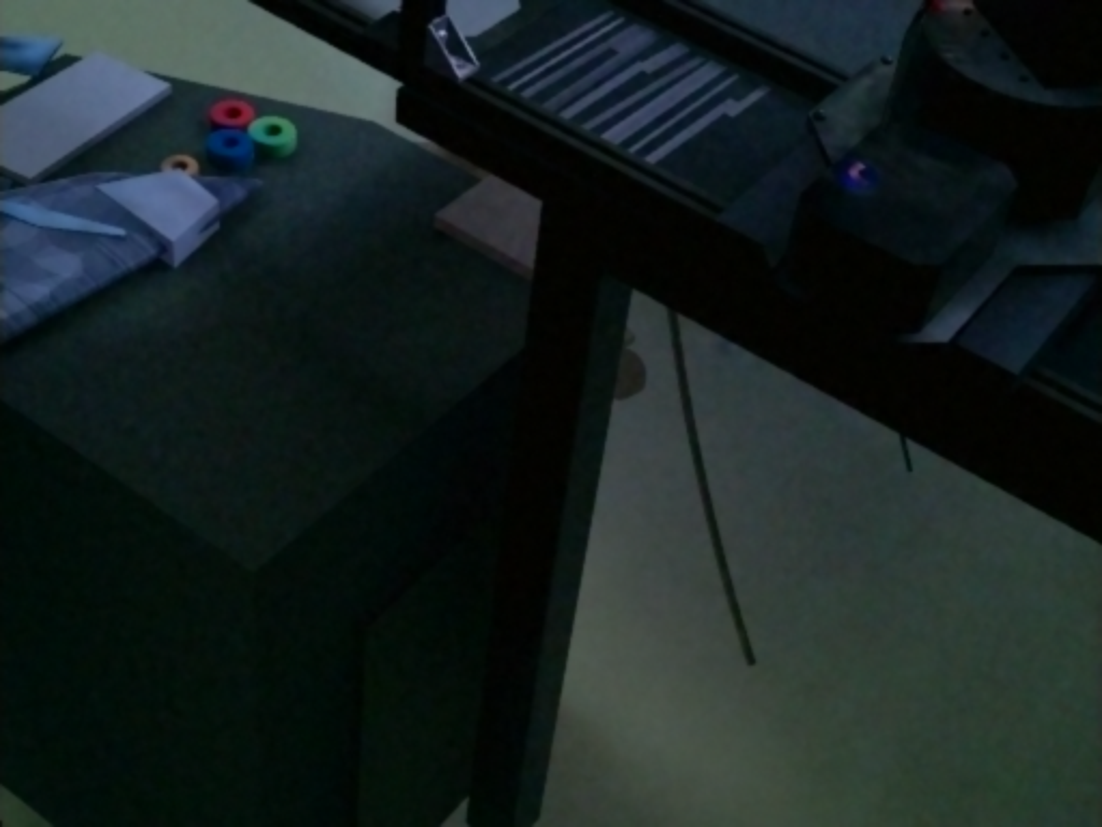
Question: I'm about to grab the blue ring at (227, 153). How wide is it?
A) 0.02 m B) 0.04 m C) 0.06 m D) 0.01 m
Answer: B

Question: How wide is the green ring at (265, 136), for grasping purposes?
A) 0.03 m B) 0.06 m C) 0.02 m
Answer: A

Question: distance camera the red ring at (235, 113)
A) 0.65 m B) 2.96 m C) 0.31 m D) 1.39 m
Answer: D

